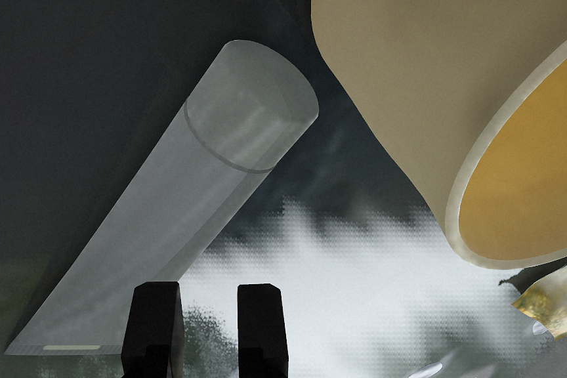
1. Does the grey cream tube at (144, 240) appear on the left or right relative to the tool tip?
The answer is left.
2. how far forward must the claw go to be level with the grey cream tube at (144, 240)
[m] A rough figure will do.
Approximately 0.06 m.
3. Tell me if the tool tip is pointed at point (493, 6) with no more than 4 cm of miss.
no
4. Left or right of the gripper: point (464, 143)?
The answer is right.
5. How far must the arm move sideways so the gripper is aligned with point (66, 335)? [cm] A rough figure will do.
Roughly 6 cm to the left.
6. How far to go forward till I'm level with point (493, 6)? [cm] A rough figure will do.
Still 3 cm.
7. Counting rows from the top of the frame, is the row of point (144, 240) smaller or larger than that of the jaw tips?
The row number is smaller for point (144, 240).
